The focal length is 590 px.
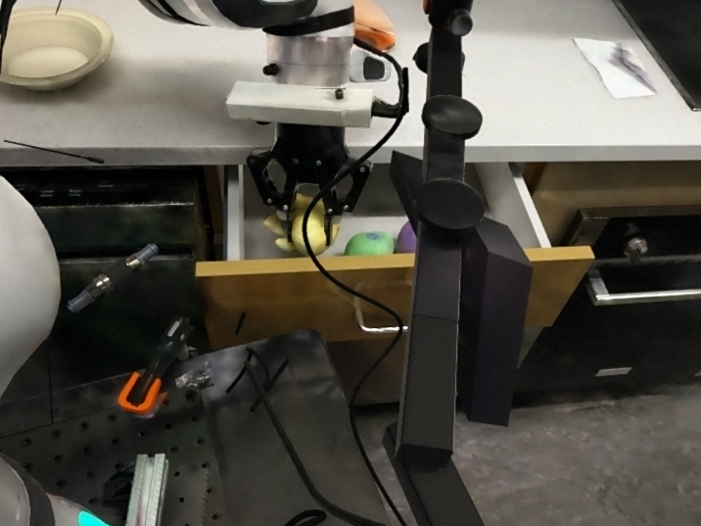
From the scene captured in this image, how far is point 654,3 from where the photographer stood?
100.6cm

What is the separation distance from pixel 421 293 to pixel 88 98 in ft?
1.951

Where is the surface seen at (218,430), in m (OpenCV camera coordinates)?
(-0.136, 0.175, 0.617)

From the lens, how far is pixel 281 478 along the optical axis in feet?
1.936

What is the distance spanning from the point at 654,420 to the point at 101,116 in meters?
1.452

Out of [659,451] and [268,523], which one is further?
[659,451]

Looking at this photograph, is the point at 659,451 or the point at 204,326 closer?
the point at 204,326

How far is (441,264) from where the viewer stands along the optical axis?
0.957 ft

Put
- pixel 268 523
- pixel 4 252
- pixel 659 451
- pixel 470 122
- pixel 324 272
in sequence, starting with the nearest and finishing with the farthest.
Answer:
pixel 4 252
pixel 470 122
pixel 324 272
pixel 268 523
pixel 659 451

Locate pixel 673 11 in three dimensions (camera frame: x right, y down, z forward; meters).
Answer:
(0.561, -0.437, 0.994)

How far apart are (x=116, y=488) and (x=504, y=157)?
1.883 feet

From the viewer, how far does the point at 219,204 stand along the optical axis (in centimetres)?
81.1

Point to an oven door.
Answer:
[676, 342]

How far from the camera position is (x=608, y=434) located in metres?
1.442

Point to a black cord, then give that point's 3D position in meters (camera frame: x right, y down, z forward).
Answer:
[326, 187], at (-0.019, -0.061, 0.477)

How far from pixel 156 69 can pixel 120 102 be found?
0.077 meters

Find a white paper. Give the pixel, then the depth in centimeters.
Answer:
(627,75), 85.3 centimeters

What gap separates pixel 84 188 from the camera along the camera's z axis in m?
0.714

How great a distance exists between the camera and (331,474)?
0.596 m

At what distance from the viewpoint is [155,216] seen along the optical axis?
72.5 centimetres
